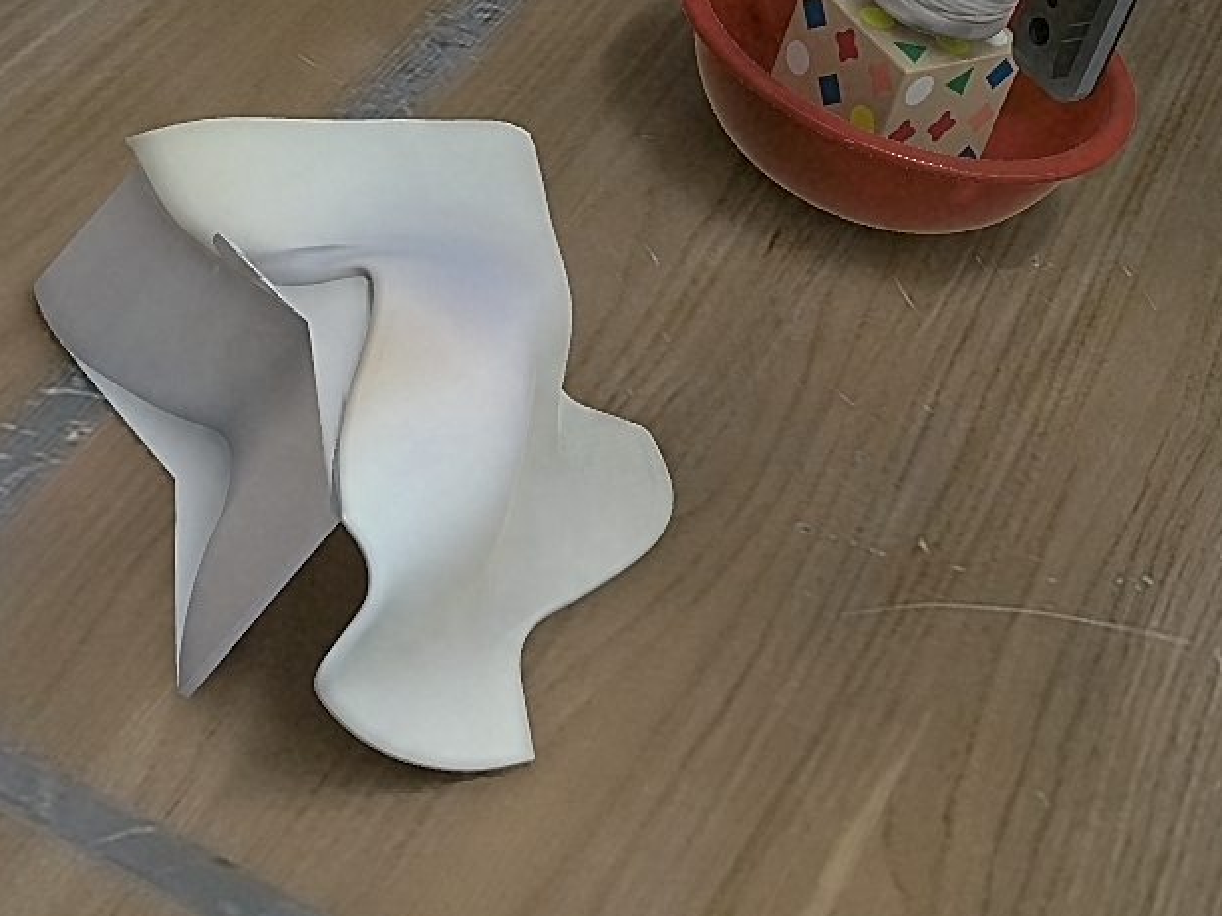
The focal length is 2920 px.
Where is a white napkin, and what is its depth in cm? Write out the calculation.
Position in the image: (297, 314)
Endpoints: (254, 117), (492, 770)
Span in pixels = sqrt((492 - 254)**2 + (770 - 117)**2) = 695 px
Actual span ~ 19.1 cm
Distance = focal length * actual span / span in pixels = 2920 * 19.1 / 695 = 80.2 cm
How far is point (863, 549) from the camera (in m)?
0.86
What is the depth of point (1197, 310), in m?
1.01
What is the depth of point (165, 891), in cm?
69.3
